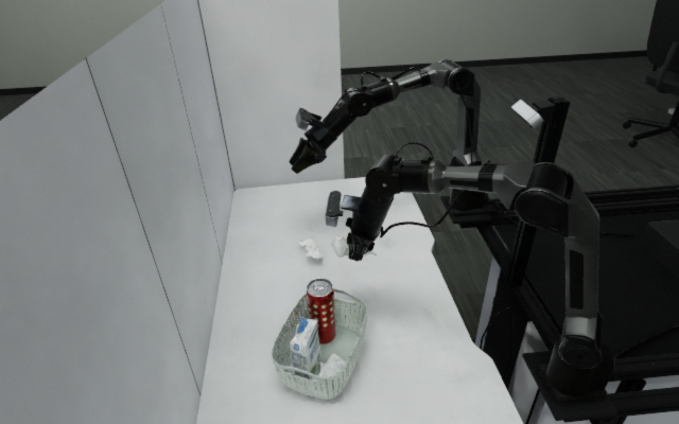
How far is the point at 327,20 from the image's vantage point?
1278 millimetres

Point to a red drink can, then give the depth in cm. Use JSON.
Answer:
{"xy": [315, 300], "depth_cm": 88.2}

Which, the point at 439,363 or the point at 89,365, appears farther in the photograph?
the point at 439,363

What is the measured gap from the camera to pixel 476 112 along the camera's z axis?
1.158 metres

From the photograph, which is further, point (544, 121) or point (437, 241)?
point (437, 241)

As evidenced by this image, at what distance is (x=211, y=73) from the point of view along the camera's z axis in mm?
1319

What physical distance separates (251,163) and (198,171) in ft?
1.511

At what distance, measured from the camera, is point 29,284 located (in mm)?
380

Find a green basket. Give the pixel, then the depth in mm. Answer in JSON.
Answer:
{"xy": [343, 342], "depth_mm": 965}

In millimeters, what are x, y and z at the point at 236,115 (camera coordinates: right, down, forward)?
(-327, -307, 1396)

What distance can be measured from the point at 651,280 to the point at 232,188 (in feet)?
4.079

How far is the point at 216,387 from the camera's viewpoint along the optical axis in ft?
2.914

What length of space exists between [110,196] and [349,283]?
68.1 cm

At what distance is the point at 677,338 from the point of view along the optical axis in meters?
0.954

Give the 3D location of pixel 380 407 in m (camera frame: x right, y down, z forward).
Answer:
(0.078, 0.372, 0.839)

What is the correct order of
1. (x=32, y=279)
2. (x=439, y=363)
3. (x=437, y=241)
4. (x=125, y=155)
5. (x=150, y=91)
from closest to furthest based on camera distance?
(x=32, y=279)
(x=125, y=155)
(x=150, y=91)
(x=439, y=363)
(x=437, y=241)

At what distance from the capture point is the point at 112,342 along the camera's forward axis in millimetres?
524

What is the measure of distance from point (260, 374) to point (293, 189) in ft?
2.432

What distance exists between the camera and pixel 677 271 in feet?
3.617
